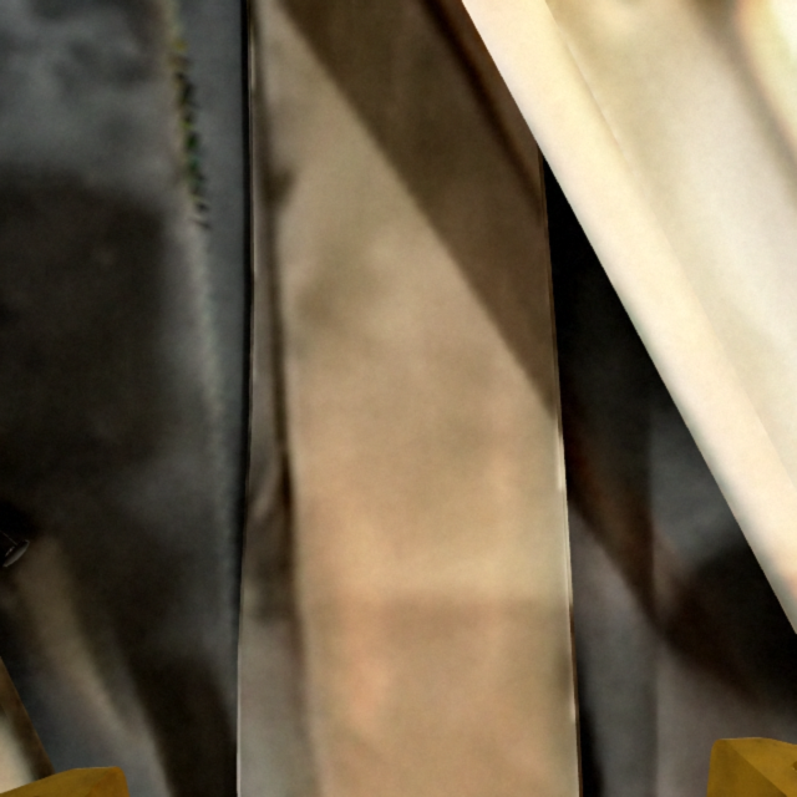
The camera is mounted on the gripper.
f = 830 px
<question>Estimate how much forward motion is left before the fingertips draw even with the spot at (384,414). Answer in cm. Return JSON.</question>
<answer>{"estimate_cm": 4.3}</answer>
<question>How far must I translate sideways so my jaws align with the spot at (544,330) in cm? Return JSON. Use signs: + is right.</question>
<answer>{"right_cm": 1.9}</answer>
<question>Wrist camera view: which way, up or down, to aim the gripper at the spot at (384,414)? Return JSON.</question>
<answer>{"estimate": "up"}</answer>
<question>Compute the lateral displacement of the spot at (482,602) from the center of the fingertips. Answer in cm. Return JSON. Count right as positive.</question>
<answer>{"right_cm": 1.0}</answer>
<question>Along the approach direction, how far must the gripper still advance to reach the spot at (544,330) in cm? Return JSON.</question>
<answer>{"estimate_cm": 4.6}</answer>
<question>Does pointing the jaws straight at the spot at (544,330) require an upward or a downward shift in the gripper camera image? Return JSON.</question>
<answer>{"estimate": "up"}</answer>
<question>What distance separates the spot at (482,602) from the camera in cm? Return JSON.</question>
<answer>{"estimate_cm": 12.3}</answer>
